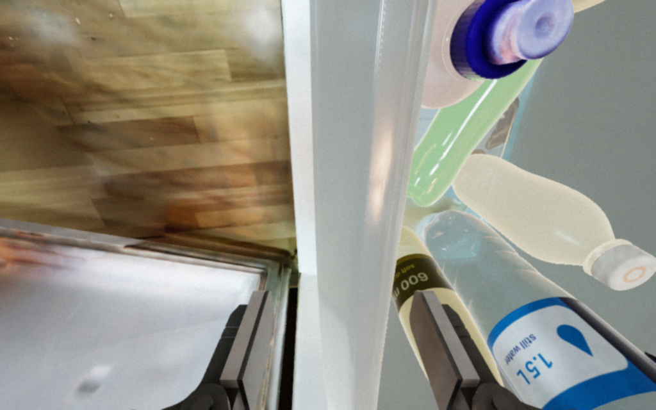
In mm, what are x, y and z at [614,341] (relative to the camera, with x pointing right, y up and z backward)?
(186, -88, -161)

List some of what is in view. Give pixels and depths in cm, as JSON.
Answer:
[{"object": "white cap bottle", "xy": [543, 228], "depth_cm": 19.0}]

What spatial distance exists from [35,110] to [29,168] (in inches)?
3.83

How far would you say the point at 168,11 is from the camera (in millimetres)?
310

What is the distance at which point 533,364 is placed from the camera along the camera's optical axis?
0.562ft

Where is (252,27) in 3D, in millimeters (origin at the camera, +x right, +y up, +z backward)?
(-98, 231, -323)

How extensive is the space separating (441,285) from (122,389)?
0.334m

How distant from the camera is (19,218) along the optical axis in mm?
420

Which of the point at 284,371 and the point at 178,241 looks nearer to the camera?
the point at 284,371

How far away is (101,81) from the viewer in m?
0.339

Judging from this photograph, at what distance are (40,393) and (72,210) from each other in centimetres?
29.7

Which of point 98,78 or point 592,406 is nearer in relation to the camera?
point 592,406

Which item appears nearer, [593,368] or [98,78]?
[593,368]

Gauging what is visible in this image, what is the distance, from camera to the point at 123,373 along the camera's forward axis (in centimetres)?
26.3

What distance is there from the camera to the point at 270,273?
0.403 m

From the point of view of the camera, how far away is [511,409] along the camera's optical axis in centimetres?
6.3

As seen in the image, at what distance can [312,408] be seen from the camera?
0.789ft

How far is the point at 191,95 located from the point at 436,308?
0.401 m
